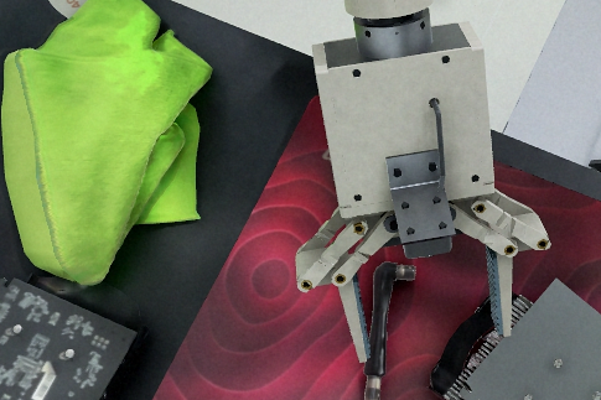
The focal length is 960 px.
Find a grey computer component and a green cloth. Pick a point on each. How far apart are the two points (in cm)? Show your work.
Grey computer component: at (595, 359), depth ≈ 67.3 cm
Green cloth: at (123, 147), depth ≈ 70.8 cm
Offset in the image plane ≈ 37.5 cm
Depth offset = 70.8 - 67.3 = 3.5 cm
Distance = √(offset in the image plane² + depth offset²) = √(37.5² + 3.5²) = 37.7 cm
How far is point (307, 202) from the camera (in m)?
0.744
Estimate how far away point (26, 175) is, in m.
0.722
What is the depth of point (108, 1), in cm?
78.9
